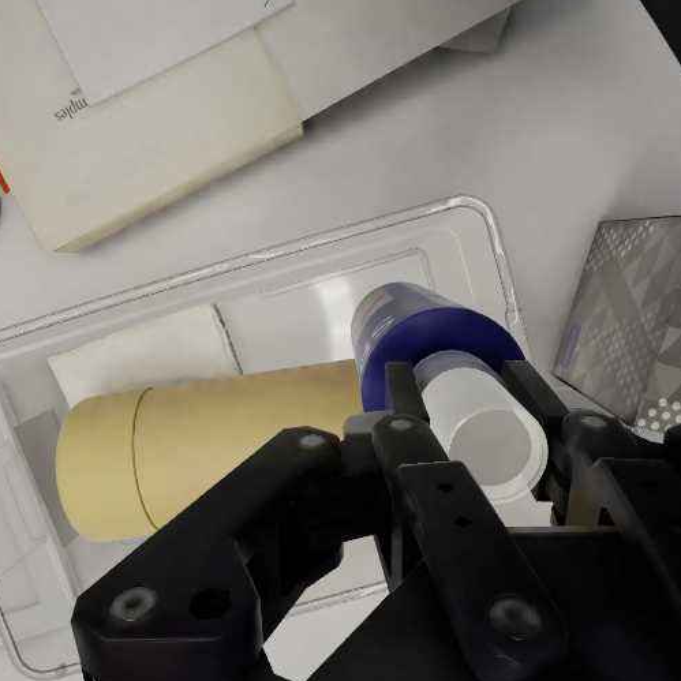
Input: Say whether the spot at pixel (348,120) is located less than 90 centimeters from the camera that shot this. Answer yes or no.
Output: yes
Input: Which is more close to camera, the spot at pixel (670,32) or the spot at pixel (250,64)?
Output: spot at pixel (250,64)
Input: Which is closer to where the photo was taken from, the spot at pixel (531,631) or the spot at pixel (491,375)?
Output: spot at pixel (531,631)
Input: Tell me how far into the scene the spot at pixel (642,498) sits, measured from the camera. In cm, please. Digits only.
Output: 9.0
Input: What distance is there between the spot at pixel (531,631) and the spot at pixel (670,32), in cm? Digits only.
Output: 130.4
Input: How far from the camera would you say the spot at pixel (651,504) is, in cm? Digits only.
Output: 8.9
